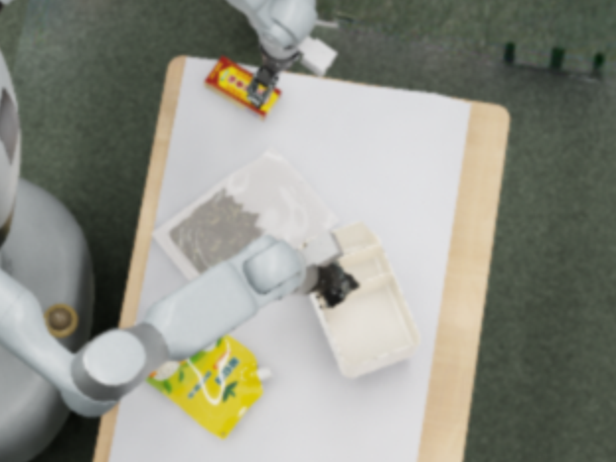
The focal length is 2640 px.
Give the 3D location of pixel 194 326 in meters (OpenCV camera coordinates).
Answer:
(-0.168, 0.142, 3.927)

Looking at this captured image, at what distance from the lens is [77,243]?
4.82 m

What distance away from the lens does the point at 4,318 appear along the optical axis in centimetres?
381.8

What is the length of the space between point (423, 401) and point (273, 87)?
0.57 metres

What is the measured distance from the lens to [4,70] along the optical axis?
12.868ft

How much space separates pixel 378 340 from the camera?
4.34m

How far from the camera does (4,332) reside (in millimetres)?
3824

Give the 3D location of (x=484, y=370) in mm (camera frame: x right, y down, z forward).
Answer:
(336, 264, 5018)

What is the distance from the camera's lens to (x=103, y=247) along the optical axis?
16.667 ft

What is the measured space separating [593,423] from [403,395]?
29.24 inches

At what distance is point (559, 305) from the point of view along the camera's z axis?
199.61 inches

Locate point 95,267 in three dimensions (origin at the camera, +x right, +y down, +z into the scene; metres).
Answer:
(-0.406, 0.070, 5.065)

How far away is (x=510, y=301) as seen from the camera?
5069 millimetres

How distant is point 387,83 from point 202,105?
77.6 centimetres

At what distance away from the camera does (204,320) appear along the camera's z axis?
3.94 metres

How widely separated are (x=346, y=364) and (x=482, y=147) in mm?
525

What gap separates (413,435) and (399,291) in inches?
9.37
